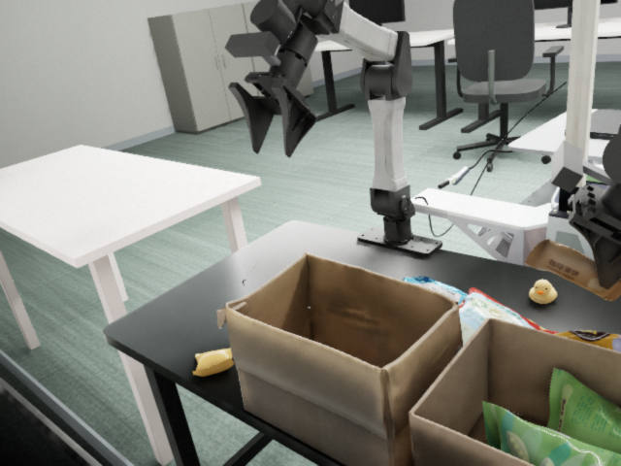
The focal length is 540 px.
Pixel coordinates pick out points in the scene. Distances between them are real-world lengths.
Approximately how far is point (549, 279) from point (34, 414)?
1661mm

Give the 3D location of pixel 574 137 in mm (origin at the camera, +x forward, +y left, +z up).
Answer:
(1037, -512, 185)

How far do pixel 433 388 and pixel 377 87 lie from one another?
68.6cm

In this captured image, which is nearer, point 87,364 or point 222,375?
point 222,375

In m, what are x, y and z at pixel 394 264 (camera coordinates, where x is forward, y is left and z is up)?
(1.181, -0.185, -0.070)

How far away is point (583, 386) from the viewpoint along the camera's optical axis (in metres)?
0.639

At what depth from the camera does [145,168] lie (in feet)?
6.067

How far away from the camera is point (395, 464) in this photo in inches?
25.35

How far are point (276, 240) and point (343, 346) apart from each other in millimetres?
545

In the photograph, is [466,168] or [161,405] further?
[466,168]

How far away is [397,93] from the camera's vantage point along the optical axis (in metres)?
1.082

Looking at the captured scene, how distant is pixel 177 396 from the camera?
1.175 meters

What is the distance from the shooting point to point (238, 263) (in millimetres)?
1294

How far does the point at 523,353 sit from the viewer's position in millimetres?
695

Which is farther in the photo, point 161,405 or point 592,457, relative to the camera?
point 161,405

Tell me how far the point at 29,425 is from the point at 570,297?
5.816 ft

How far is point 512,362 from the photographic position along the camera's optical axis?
27.99 inches
